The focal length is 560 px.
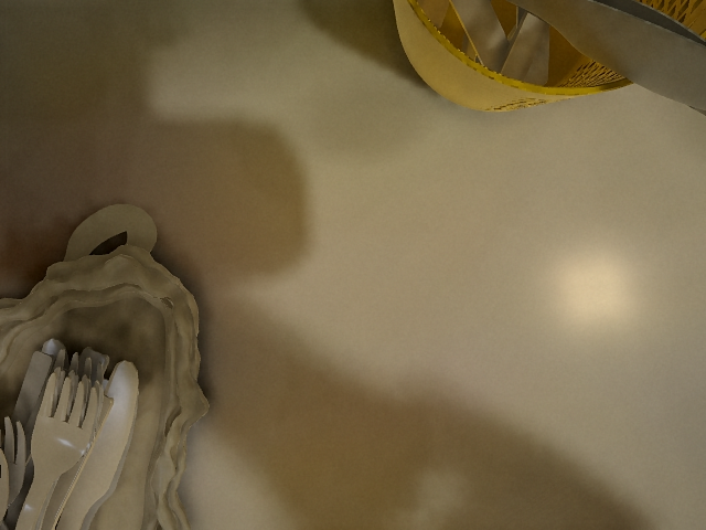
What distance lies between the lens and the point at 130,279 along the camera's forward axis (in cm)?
25.0

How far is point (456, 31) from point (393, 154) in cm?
5.6

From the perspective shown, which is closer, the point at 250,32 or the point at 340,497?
the point at 250,32

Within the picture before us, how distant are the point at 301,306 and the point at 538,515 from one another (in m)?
0.153

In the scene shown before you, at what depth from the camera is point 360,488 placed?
0.904ft

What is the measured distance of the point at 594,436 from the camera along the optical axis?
0.264 m

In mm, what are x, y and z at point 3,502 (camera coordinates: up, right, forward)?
(-104, -153, 246)

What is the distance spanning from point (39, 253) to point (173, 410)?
0.319 feet

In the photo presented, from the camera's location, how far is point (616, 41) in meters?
0.135

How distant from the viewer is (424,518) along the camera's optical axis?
10.87 inches

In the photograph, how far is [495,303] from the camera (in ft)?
0.840

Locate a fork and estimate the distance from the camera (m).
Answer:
(71, 442), 0.248 m

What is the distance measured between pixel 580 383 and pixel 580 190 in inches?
3.50

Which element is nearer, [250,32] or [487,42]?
[487,42]

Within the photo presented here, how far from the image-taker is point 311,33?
24.1cm

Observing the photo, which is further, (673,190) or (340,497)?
(340,497)

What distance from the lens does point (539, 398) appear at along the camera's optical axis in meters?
0.262

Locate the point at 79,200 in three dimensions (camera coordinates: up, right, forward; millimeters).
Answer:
(30, -126, 259)
